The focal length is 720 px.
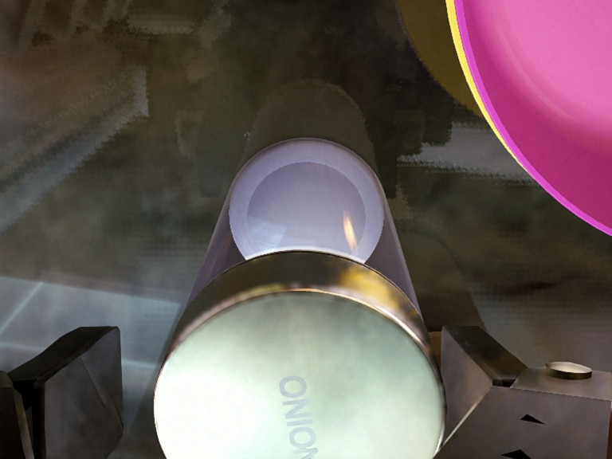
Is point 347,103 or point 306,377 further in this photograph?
point 347,103

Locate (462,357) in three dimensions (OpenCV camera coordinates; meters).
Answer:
(0.024, 0.020, 0.112)

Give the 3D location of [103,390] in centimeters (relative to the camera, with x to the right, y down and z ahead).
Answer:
(-3.4, 2.7, 12.0)

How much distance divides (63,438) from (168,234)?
0.319ft

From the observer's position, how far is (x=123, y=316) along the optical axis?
0.204 metres

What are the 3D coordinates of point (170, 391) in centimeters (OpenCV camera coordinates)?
(-2.0, 2.4, 10.4)

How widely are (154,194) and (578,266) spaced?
0.117 m

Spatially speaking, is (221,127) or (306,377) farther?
(221,127)

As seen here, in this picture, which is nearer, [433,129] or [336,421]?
[336,421]

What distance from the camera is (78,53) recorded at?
0.178 m

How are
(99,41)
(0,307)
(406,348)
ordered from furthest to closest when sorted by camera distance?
(0,307), (99,41), (406,348)

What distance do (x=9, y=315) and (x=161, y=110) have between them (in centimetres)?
7.5

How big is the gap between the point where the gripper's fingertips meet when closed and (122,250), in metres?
0.078

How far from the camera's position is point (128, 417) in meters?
0.216

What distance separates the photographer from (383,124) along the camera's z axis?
0.184 m

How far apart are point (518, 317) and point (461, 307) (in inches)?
0.64

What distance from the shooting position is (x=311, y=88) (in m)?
0.181

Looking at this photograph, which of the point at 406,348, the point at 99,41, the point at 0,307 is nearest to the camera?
the point at 406,348

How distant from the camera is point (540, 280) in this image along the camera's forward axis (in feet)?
0.651

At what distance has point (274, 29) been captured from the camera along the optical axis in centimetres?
17.6

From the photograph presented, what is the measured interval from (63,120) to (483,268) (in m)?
0.118

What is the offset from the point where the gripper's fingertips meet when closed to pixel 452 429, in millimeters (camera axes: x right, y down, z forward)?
(29, 5, -18)

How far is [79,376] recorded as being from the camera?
109 mm

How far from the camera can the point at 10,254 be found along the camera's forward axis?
198mm

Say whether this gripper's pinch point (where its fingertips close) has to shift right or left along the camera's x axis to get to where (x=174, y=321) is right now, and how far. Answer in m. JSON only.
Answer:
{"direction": "left", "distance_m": 0.033}

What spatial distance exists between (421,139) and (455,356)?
8.1cm

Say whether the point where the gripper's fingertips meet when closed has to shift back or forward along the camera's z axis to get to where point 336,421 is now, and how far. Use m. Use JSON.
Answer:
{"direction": "back", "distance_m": 0.032}
